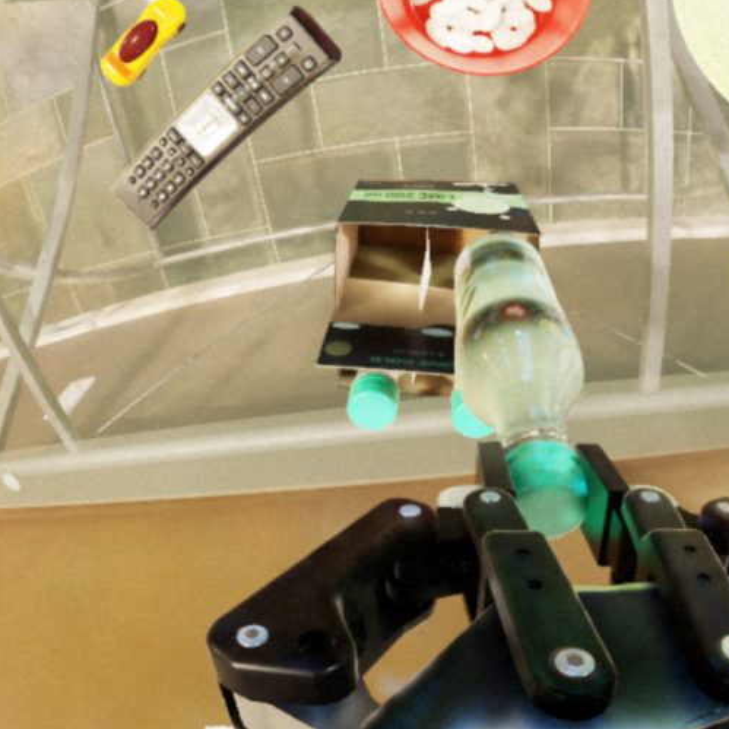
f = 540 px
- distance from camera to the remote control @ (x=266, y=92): 32.1 cm
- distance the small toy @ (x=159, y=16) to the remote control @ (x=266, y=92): 10.1 cm
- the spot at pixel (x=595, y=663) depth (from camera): 5.7 cm
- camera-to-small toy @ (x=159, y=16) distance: 30.4 cm
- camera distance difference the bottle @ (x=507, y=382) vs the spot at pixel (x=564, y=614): 10.6 cm
